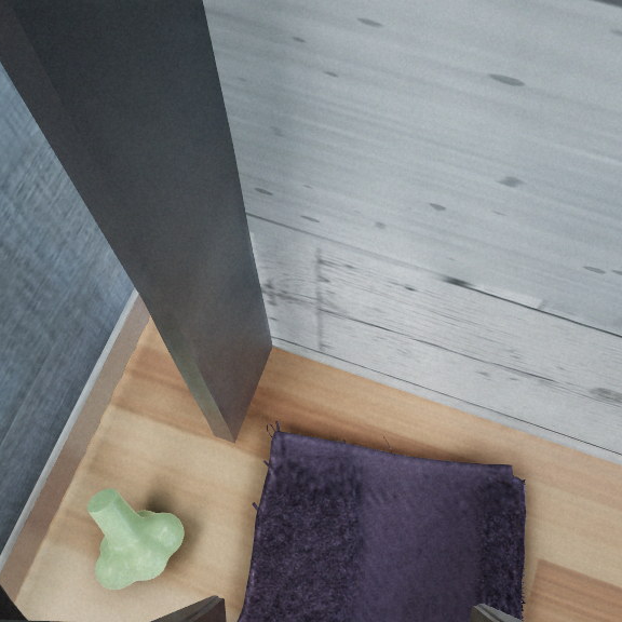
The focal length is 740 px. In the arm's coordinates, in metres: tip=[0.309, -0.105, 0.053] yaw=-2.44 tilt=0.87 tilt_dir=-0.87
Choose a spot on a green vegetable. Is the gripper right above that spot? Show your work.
Green vegetable: pixel (146, 549)
Where the gripper would land: (341, 614)
Gap right in the picture ≈ -0.073 m
Gap up in the picture ≈ 0.020 m
Picture right, in the arm's axes = (cos(yaw), sin(yaw)) = (cos(-2.44), sin(-2.44)) = (-0.764, -0.645)
Picture up, in the arm's axes = (-sin(yaw), cos(yaw)) = (0.645, -0.764)
Move = gap right × picture right + gap up × picture up = -0.073 × (-0.764, -0.645) + 0.020 × (0.645, -0.764) = (0.069, 0.032) m
New position = tip + move = (0.309, -0.105) + (0.069, 0.032) = (0.378, -0.073) m
Length of the move = √(0.069² + 0.032²) = 0.076 m
Lined up (within 0.02 m)? 0.076 ≥ 0.02, so no
